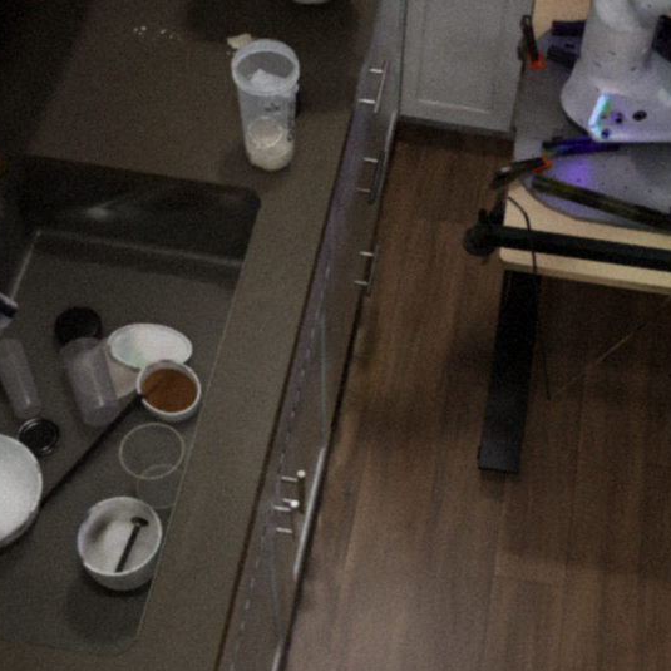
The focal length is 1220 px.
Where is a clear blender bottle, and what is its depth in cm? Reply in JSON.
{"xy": [271, 95], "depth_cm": 168.0}
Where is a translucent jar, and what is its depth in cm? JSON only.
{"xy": [97, 403], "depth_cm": 174.5}
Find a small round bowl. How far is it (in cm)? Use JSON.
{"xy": [179, 399], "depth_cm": 179.8}
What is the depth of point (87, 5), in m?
1.980
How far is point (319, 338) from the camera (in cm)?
207.9
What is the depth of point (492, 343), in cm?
281.2
